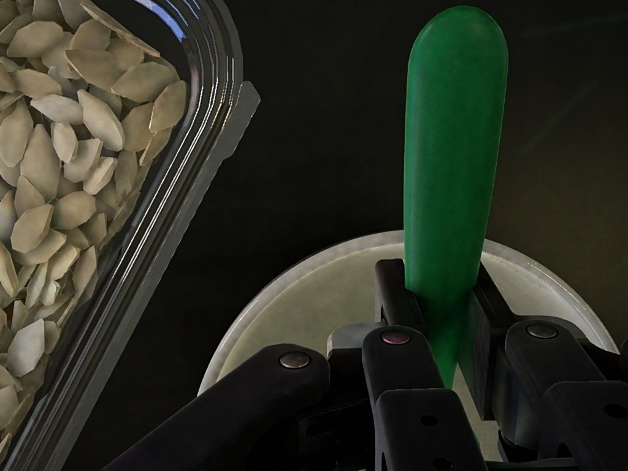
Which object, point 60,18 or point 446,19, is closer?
point 446,19

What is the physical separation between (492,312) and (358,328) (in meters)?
0.03

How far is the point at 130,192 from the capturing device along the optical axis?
0.683 ft

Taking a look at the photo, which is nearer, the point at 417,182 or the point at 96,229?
the point at 417,182

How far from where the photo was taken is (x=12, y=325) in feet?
0.67

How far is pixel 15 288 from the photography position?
0.20 m

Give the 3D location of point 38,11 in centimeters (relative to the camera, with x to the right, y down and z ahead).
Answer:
(-7.6, -6.2, 19.8)

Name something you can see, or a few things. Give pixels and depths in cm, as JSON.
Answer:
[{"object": "green spoon", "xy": [460, 67], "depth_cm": 12.1}]

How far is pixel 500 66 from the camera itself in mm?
123

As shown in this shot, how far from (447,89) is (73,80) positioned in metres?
0.12

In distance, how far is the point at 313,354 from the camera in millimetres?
123

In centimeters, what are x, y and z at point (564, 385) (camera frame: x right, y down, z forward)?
(3.6, 2.2, 10.4)

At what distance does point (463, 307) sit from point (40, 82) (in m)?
0.13

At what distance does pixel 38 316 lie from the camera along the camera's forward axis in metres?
0.20

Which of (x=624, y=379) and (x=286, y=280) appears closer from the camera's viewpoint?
(x=624, y=379)

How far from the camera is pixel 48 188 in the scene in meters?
0.20

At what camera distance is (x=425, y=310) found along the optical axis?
6.01 inches

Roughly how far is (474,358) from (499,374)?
0.01 meters
